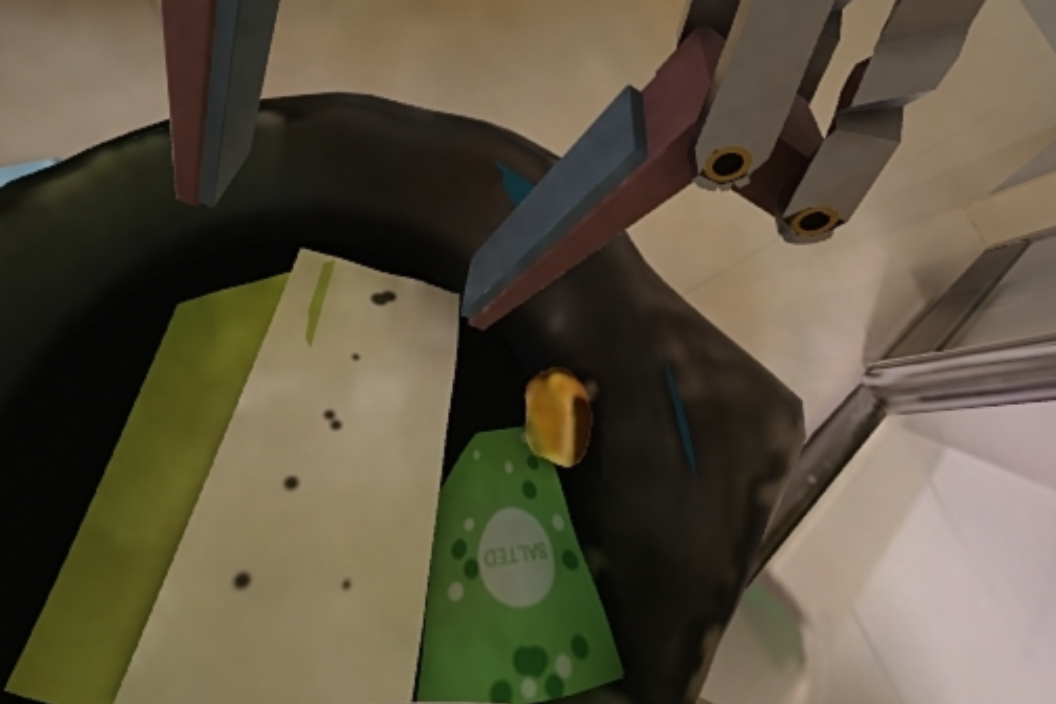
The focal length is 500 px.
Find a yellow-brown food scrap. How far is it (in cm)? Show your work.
Pixel: (550, 426)
Opposite edges: (559, 367), (559, 464)
Apparent size = 464 - 367 = 97 px
Physical size ~ 4.7 cm
Depth = focal length * physical size / apparent size = 500 * 4.7 / 97 = 24.2 cm
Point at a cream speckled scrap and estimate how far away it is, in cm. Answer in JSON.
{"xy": [290, 629], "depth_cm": 15.0}
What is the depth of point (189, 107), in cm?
8.4
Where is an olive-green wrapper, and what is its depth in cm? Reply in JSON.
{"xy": [95, 598], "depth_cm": 13.8}
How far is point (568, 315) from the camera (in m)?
0.252
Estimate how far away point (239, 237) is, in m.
0.231
